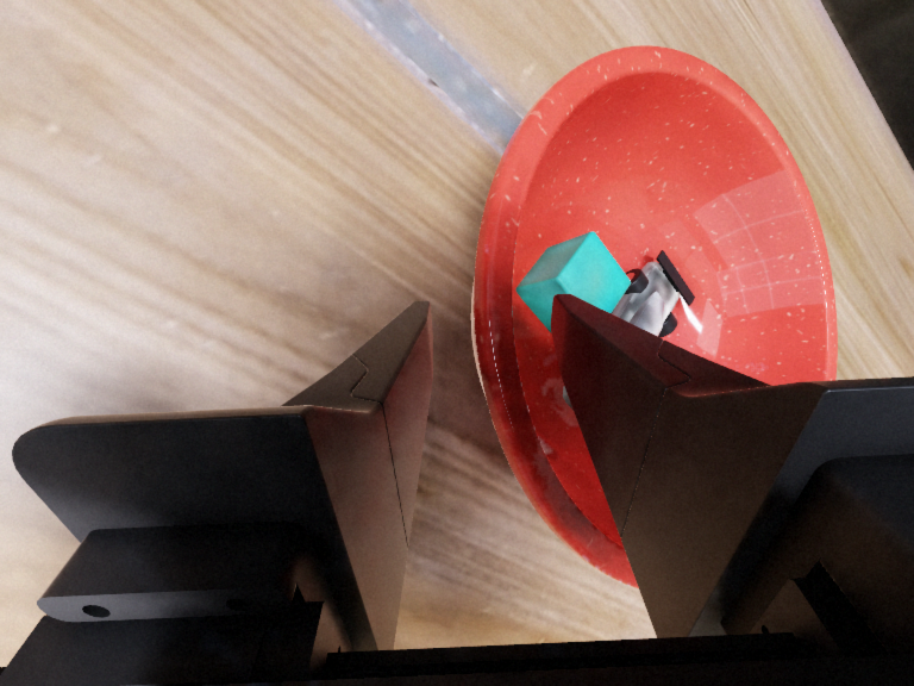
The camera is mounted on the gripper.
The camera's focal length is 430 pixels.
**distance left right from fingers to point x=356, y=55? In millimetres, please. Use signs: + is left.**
+41

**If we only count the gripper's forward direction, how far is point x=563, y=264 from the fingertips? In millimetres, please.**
35

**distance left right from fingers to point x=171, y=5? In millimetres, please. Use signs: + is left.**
+86

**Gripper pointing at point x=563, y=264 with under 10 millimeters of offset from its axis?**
no

